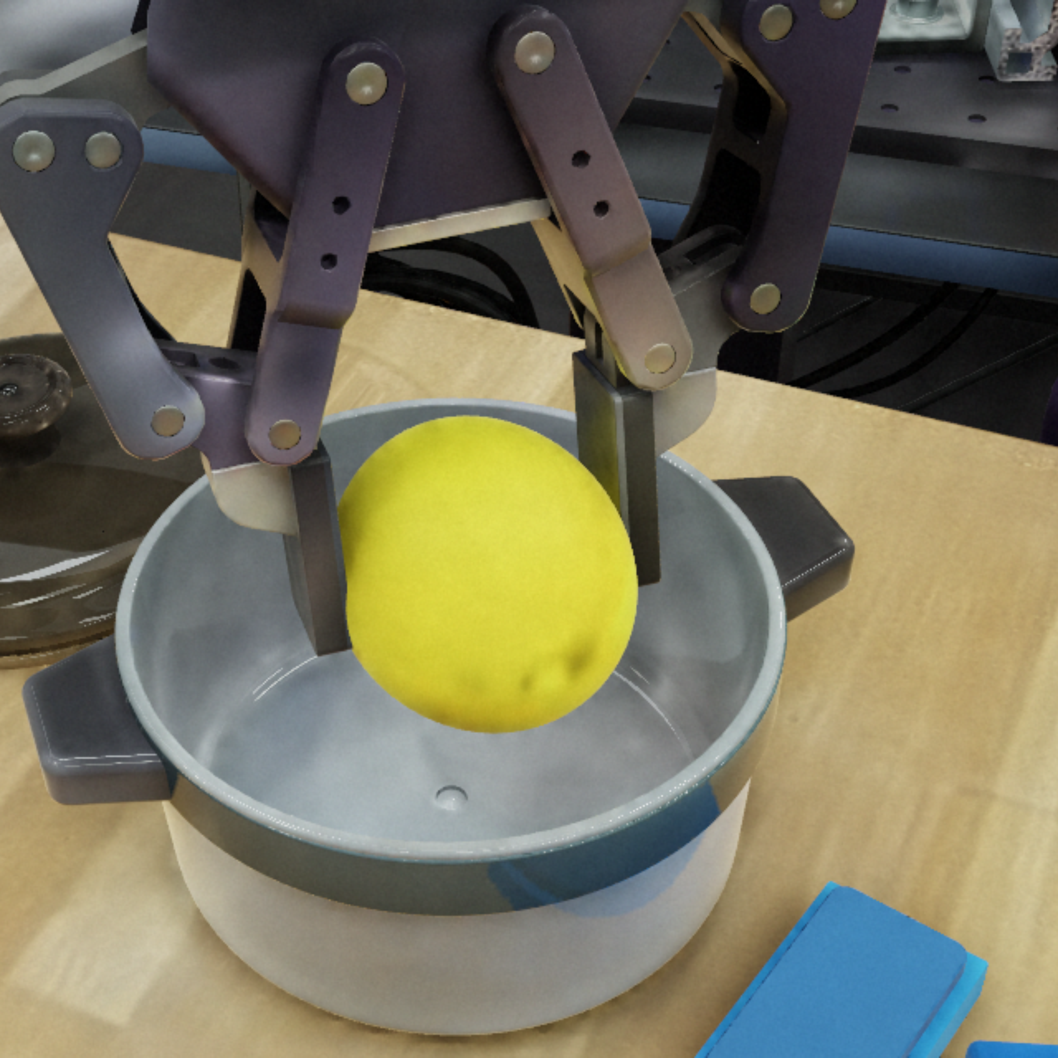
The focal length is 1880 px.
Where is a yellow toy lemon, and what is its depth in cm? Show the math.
Location: (476, 643)
Edge pixels: (476, 416), (503, 731)
Span in the image = √((503 - 476)² + (731 - 416)²) = 316 px
Physical span ≈ 5.3 cm
Depth = focal length · physical span / span in the image = 1880 · 5.3 / 316 = 31.5 cm
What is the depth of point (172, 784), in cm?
33.4
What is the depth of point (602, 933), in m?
0.332
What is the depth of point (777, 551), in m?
0.361
